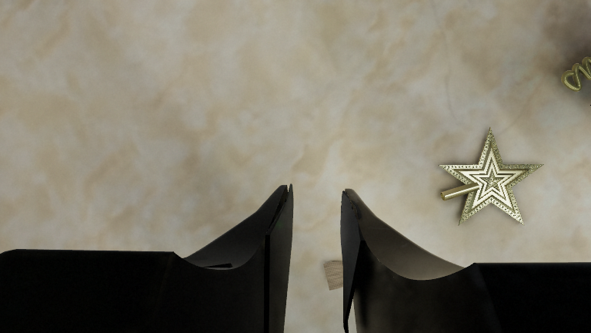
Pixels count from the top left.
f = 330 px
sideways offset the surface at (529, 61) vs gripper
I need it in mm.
Best guess: 201 mm to the right.
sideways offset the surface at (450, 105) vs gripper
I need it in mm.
Best guess: 133 mm to the right.
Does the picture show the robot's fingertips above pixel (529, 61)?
No.
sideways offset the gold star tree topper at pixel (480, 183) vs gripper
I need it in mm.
Best guess: 159 mm to the right.
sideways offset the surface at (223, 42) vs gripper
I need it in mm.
Best guess: 88 mm to the left.
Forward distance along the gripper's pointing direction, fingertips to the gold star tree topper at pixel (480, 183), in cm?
9.8 cm in the pointing direction.
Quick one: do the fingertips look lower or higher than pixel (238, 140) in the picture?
In the picture, the fingertips appear lower than pixel (238, 140).
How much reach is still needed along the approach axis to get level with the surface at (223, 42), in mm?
The surface at (223, 42) is 217 mm ahead.
